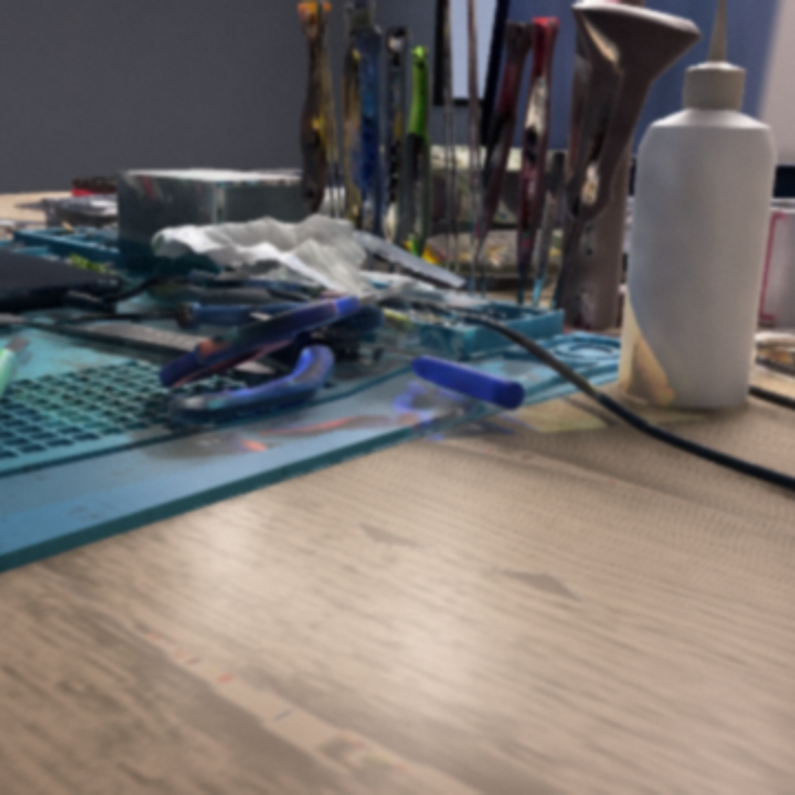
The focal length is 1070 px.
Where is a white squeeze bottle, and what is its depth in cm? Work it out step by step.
Pixel: (696, 261)
Edges: (683, 410), (711, 108)
Span in pixels = sqrt((711 - 683)**2 + (410 - 108)**2) = 303 px
Actual span ~ 9.3 cm
Distance from the camera = focal length * actual span / span in pixels = 1070 * 9.3 / 303 = 32.8 cm
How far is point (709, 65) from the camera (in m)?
0.329
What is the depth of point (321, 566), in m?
0.219
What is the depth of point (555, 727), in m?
0.164
